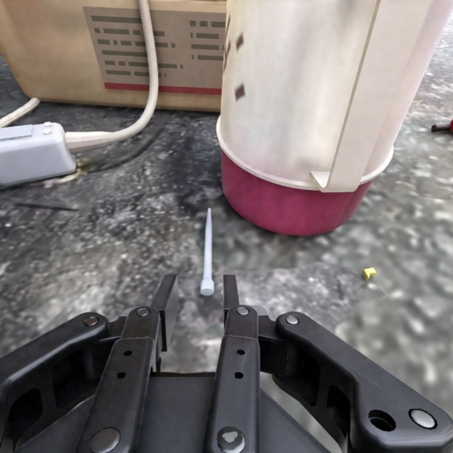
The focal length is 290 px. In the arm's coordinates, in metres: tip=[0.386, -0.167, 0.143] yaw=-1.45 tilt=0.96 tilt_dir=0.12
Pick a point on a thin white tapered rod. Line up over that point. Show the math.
Thin white tapered rod: at (207, 282)
Going straight down, the gripper lands at: (204, 328)
Offset right in the picture ≈ 0.003 m
Offset up in the picture ≈ 0.031 m
Picture right, in the arm's axes = (cos(yaw), sin(yaw)) = (cos(-1.45), sin(-1.45)) = (0.121, -0.993)
Picture up, in the arm's axes = (-sin(yaw), cos(yaw)) = (0.993, 0.121)
Move = offset right × picture right + offset up × picture up = 0.003 × (0.121, -0.993) + 0.031 × (0.993, 0.121) = (0.031, 0.001) m
Goal = tip + move = (0.386, -0.167) + (0.031, 0.001) = (0.417, -0.166) m
Length of the move = √(0.031² + 0.001²) = 0.031 m
Lined up to begin with (within 0.02 m)? 0.031 ≥ 0.02, so no
